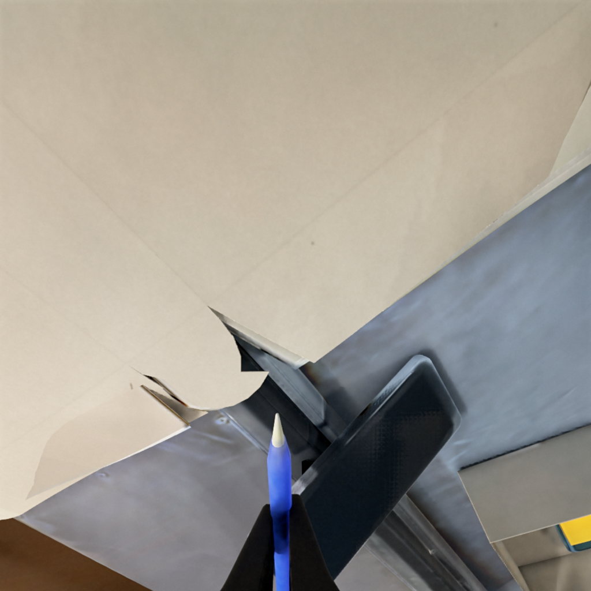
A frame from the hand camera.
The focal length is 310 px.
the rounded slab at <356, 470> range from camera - 22.0 cm.
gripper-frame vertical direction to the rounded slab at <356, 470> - Down.
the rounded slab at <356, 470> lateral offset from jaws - Right 4.7 cm.
